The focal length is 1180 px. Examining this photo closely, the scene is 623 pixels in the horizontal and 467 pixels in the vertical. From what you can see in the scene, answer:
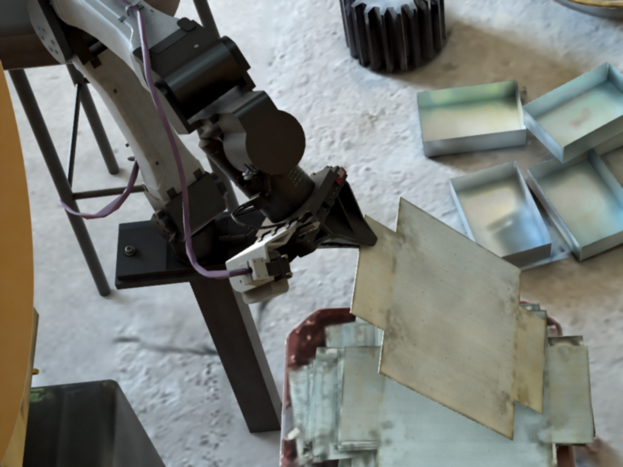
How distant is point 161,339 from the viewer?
2040 mm

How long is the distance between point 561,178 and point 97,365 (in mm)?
887

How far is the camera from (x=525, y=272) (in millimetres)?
2018

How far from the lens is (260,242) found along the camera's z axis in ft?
3.636

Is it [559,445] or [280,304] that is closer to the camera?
[559,445]

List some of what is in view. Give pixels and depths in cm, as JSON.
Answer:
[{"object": "metal sheet", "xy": [449, 311], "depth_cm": 123.5}, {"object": "grey metal tray", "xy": [497, 121], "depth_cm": 221.6}]

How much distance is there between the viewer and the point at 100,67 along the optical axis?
4.192 ft

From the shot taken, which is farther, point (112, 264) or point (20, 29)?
point (112, 264)

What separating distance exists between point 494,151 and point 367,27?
0.340 meters

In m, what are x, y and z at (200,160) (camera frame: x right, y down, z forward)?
(-0.214, -0.141, 2.263)

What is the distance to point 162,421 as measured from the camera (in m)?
1.947

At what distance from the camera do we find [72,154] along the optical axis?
1.951 meters

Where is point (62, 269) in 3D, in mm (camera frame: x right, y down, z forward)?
(-456, 66, 2157)

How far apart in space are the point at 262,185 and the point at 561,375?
426 millimetres

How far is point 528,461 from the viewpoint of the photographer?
4.077 ft

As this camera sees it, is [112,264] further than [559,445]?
Yes

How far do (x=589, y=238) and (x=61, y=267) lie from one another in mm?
951

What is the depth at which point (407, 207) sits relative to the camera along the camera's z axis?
1254mm
